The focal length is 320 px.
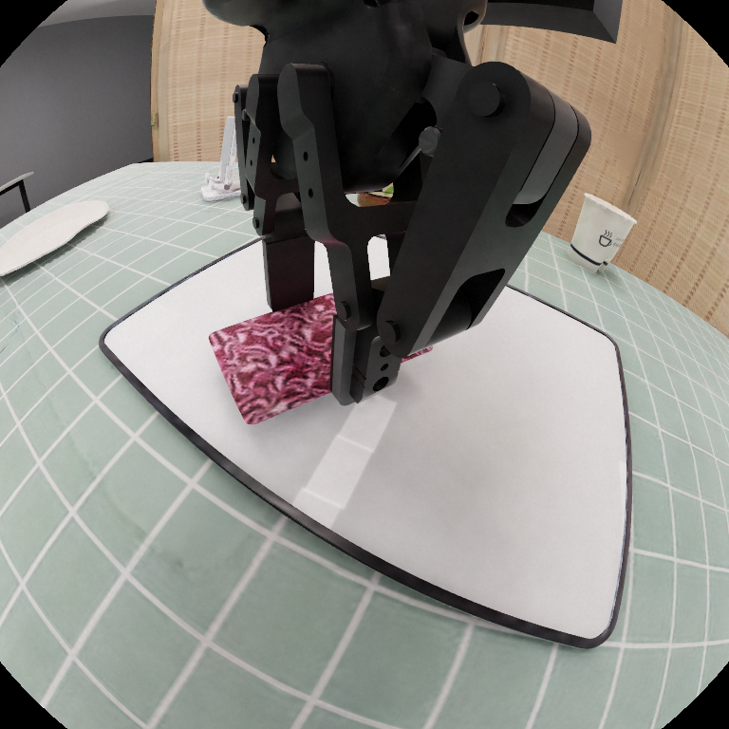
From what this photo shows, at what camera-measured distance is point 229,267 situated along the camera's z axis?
211mm

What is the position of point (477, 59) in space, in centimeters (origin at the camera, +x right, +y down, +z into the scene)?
(19.5, -52.4, 35.5)

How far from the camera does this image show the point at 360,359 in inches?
3.78

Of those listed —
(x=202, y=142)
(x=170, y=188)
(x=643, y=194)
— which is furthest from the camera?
(x=202, y=142)

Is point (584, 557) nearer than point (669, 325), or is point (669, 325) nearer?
point (584, 557)

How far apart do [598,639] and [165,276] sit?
12.68 inches

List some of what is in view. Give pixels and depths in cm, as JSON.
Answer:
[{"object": "pink patterned rectangle", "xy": [258, 382], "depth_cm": 11.8}, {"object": "white paper cup", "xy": [608, 233], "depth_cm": 26.7}, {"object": "white round plate", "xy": [28, 241], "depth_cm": 25.7}]

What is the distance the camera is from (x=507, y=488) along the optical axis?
11.7 cm

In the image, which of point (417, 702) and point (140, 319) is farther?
point (140, 319)

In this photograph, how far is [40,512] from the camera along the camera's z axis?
0.260 ft

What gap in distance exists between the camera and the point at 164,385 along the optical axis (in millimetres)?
133

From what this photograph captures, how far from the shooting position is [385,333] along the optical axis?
2.66 inches

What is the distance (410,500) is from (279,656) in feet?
0.239

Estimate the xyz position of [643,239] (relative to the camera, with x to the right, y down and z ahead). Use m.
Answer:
(0.641, -0.287, 0.511)

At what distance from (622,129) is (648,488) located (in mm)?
772

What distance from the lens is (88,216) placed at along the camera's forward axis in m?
0.299

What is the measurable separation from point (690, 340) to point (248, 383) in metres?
0.460

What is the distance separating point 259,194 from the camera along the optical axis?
0.099 meters
